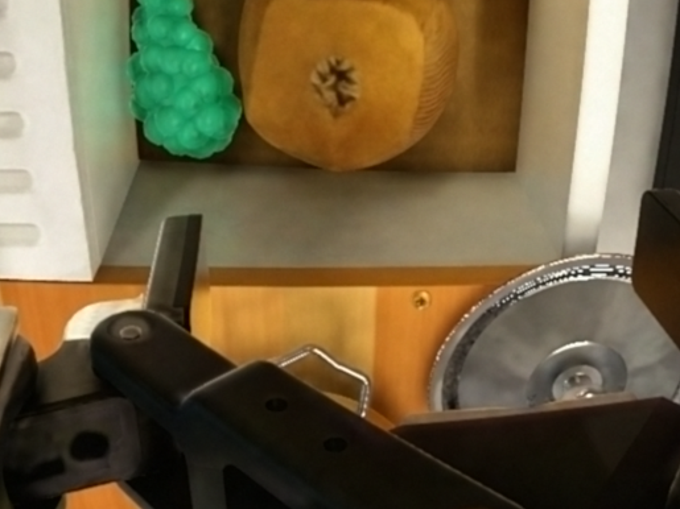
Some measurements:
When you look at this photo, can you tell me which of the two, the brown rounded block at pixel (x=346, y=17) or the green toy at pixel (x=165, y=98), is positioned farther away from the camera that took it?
The farther one is the green toy.
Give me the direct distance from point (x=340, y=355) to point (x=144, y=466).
About 163 millimeters, straight-line.
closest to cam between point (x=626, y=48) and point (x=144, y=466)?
Point (x=144, y=466) is closer.
